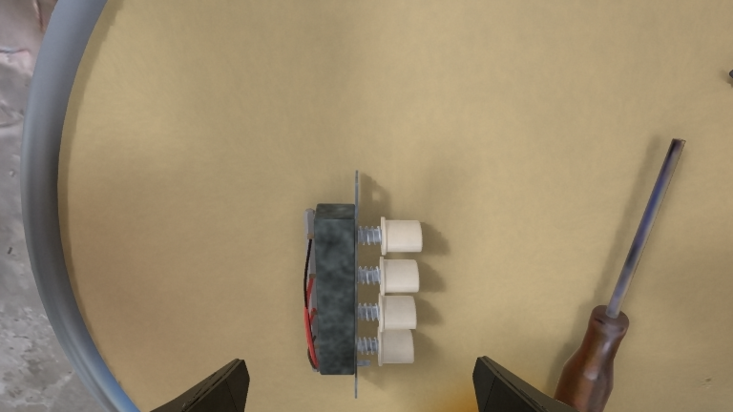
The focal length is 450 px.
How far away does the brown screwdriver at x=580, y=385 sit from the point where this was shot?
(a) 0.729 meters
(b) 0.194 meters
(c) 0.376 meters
b
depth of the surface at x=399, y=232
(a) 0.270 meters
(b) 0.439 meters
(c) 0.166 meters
c
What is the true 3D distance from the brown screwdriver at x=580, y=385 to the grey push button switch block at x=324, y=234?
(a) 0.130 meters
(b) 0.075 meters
a
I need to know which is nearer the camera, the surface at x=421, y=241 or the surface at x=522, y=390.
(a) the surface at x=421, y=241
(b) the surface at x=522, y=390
b
